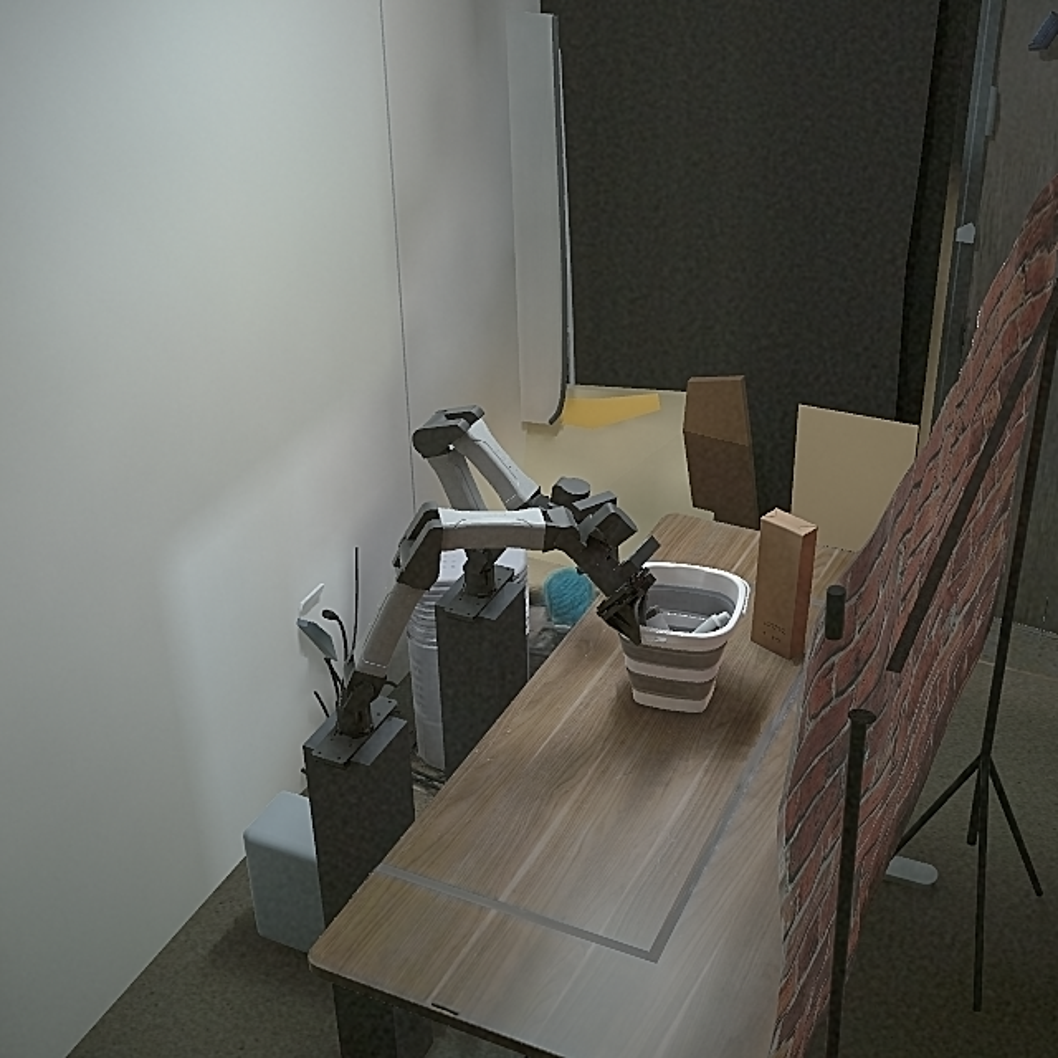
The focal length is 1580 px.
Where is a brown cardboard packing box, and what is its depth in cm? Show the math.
Pixel: (782, 562)
Edges: (755, 581), (811, 587)
Apparent span = √((811 − 755)² + (587 − 581)²) = 56 px
Actual span ≈ 10.9 cm
Depth = focal length × actual span / apparent span = 1580 × 10.9 / 56 = 307.5 cm
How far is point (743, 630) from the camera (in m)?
3.128
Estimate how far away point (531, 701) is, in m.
2.946
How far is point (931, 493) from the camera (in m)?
2.204
